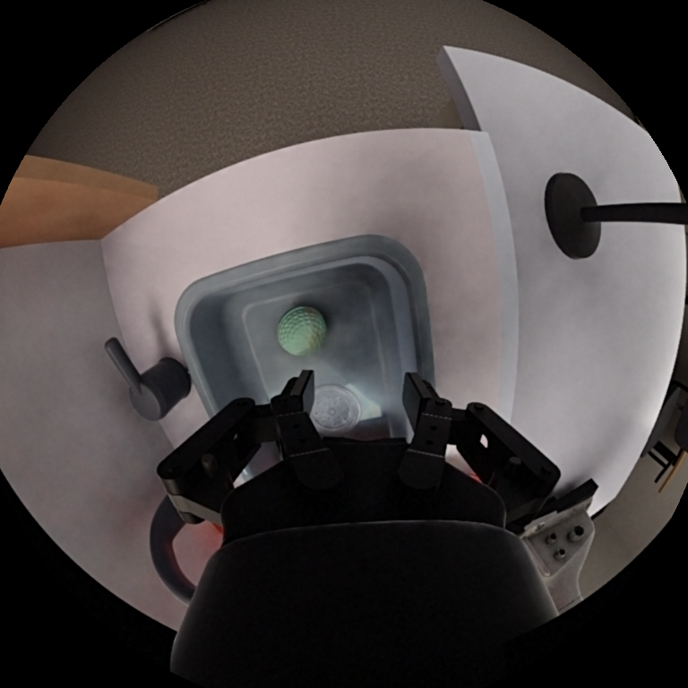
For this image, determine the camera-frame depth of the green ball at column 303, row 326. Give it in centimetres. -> 18.8 centimetres.
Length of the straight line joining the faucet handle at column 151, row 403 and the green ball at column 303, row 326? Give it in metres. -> 0.125 metres.
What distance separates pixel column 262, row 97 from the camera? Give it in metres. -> 0.628 metres.
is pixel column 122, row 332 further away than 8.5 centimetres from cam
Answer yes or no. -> Yes.
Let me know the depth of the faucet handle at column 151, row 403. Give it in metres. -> 0.137 metres.
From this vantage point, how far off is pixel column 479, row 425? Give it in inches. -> 3.7 inches.
